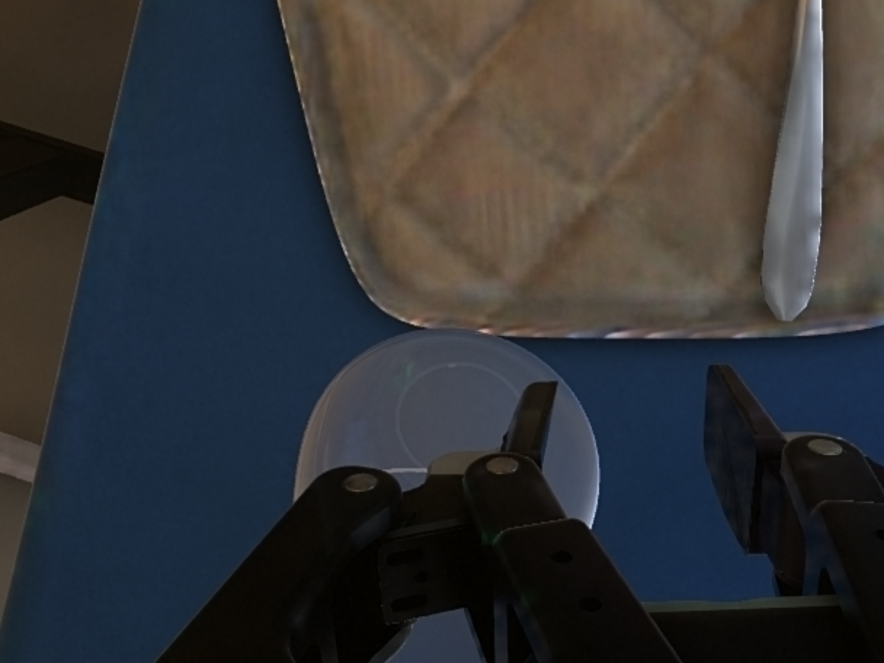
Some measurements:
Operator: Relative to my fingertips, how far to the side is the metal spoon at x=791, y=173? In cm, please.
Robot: right by 7 cm
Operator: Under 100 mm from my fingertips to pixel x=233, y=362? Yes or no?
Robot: no
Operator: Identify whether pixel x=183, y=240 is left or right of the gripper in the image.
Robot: left
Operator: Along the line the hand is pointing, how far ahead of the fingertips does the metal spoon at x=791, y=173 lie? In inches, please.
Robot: 4 in
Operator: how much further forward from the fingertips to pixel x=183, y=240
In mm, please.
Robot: 140 mm
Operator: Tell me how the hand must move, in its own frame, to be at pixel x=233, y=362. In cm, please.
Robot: left by 12 cm / down by 4 cm / forward by 14 cm
